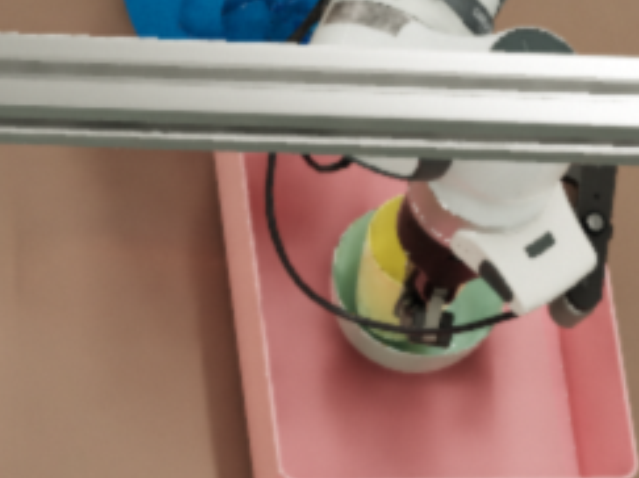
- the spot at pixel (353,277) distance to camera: 14.8 ft
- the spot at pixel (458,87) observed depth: 10.6 ft
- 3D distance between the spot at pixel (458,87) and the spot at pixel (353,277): 4.2 ft
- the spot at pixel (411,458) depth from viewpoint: 14.7 ft
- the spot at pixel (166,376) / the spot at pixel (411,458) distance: 0.6 ft
